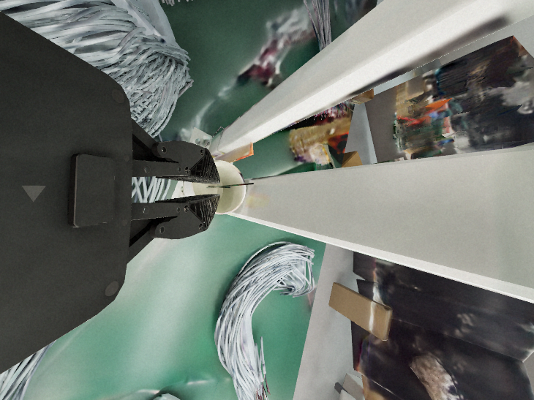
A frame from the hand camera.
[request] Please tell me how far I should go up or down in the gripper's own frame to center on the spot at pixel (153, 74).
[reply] The up/down offset of the spot at pixel (153, 74) from the tool axis, in the end effector's frame, is 23.5 centimetres up.
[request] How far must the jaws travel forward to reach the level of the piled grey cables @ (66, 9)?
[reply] 2.2 centimetres.
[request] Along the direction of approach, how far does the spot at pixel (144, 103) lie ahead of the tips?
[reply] It's 16.6 centimetres.
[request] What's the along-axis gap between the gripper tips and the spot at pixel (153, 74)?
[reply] That'd be 14.6 centimetres.
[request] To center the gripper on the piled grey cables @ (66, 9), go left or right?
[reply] Confirmed: left.
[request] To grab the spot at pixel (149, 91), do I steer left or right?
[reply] Left, I think.
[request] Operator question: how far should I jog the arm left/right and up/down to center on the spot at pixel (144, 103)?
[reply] 25.0 centimetres left and 18.7 centimetres up, then it's aligned.
